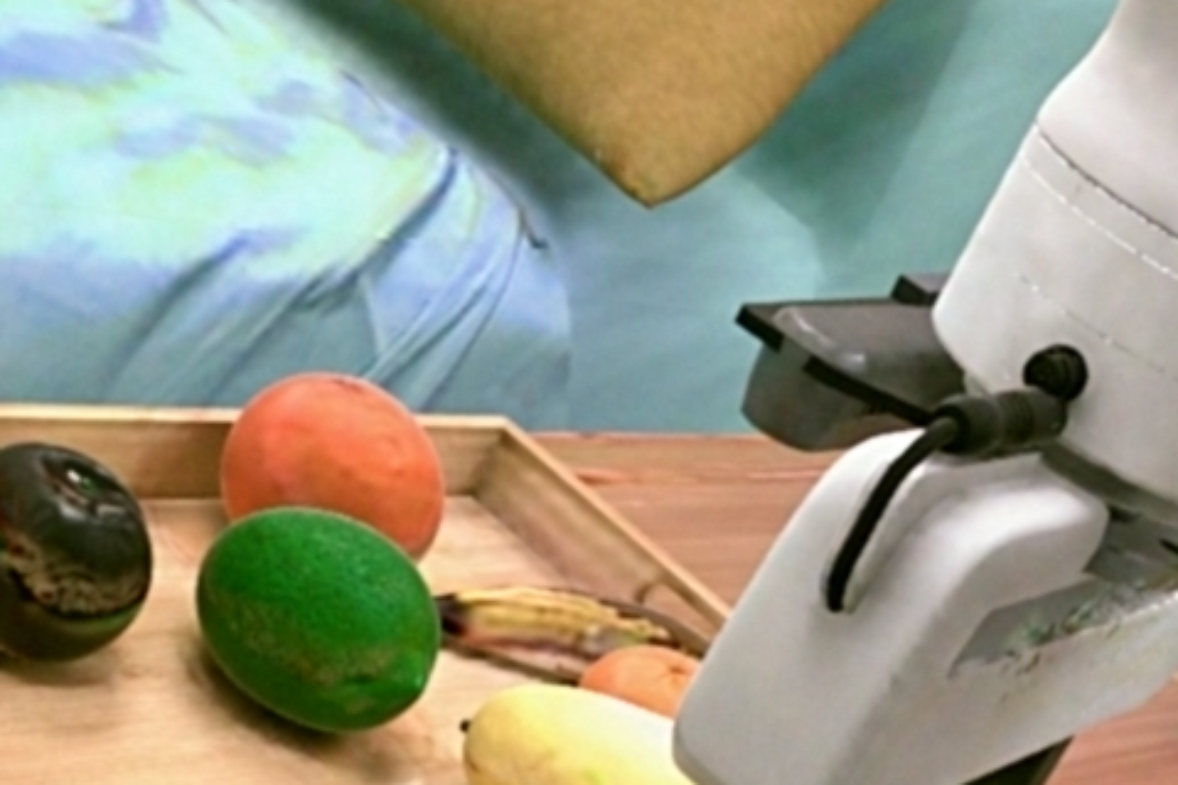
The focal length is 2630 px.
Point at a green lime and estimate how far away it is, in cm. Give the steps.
Pixel: (343, 623)
Endpoints: (202, 558), (432, 674)
Span in the image = sqrt((432 - 202)^2 + (674 - 558)^2) = 258 px
True span ≈ 8.2 cm
Distance from the camera = focal length * true span / span in the image = 2630 * 8.2 / 258 = 83.6 cm
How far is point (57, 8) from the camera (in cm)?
136.1
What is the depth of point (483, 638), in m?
0.931
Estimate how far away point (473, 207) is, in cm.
144.3
